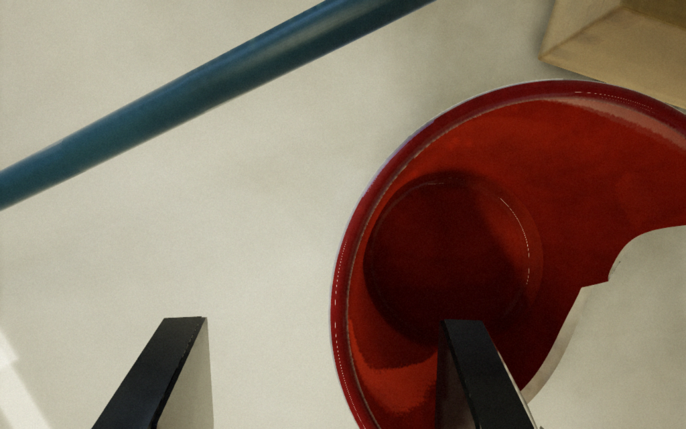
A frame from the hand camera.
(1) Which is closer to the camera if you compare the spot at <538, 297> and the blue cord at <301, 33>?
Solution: The blue cord at <301, 33>
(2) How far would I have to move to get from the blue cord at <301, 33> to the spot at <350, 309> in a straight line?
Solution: 2.0 in
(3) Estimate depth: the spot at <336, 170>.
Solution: 8.6 in
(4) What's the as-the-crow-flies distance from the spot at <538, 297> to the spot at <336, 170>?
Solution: 3.3 in
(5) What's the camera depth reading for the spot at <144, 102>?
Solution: 4.6 in
